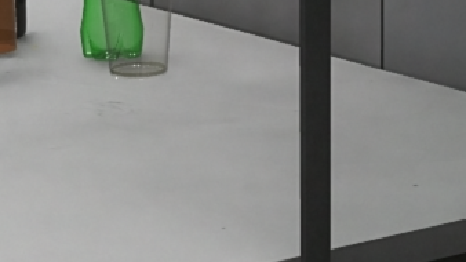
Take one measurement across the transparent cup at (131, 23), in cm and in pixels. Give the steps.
Actual size ≈ 6.3 cm
Opposite edges: (103, 23), (170, 23)
Size in pixels = 170 - 103 = 67 px
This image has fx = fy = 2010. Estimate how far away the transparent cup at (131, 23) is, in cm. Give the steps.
Distance from the camera = focal length × actual size / size in pixels = 2010 × 6.3 / 67 = 189.0 cm
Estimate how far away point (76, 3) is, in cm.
227.5
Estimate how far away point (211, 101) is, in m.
1.791
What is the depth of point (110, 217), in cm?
145.4
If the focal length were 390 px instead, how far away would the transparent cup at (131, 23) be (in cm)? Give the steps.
Distance from the camera = focal length × actual size / size in pixels = 390 × 6.3 / 67 = 36.7 cm
